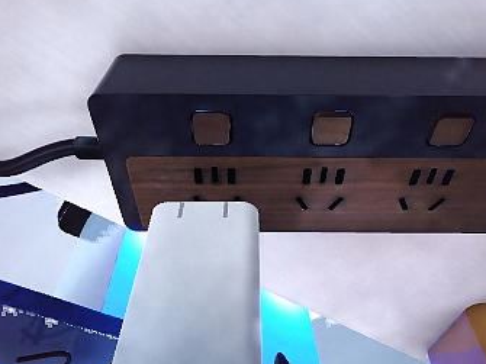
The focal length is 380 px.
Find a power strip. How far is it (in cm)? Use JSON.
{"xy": [235, 125], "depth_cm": 13.1}
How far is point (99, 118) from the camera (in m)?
0.13
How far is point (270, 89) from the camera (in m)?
0.13
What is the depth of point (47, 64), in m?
0.15
